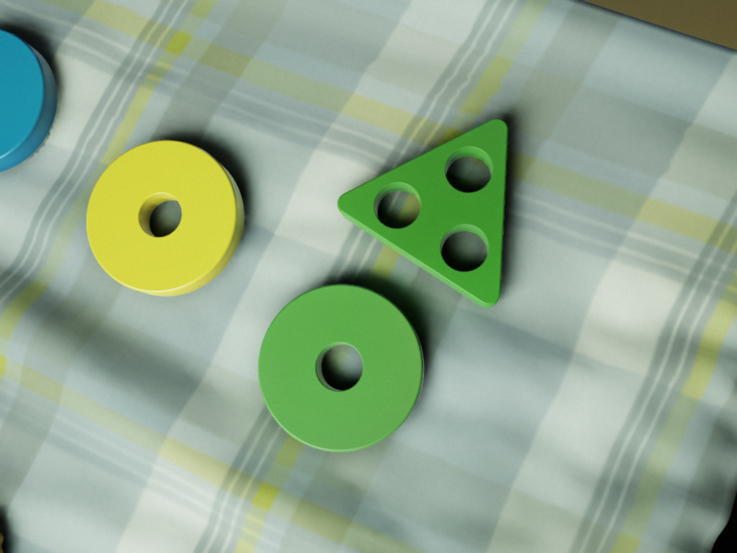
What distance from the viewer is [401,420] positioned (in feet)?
0.628

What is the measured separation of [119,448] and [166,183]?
3.01 inches

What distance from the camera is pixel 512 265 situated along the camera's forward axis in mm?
203

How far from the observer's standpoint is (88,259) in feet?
0.709

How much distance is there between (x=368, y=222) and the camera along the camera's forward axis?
0.201 meters

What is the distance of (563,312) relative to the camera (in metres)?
0.200

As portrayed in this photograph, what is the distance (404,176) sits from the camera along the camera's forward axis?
201 mm

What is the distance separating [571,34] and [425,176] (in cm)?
6.0

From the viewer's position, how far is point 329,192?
8.26 inches

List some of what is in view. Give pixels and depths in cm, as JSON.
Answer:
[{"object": "green triangle", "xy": [430, 223], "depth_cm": 19.8}, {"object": "yellow disc", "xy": [214, 212], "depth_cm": 20.6}]

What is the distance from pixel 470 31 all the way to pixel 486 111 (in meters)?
0.025

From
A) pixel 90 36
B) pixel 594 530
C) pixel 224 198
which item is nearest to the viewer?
pixel 594 530

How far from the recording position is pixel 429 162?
7.92 inches

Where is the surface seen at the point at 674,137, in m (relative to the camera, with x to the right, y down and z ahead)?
(0.085, -0.039, 0.203)

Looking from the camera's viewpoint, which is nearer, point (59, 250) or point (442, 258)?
point (442, 258)

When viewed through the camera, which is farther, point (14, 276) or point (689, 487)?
point (14, 276)

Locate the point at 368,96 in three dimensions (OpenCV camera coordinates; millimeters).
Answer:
(0, -53, 215)

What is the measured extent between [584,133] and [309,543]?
0.446ft
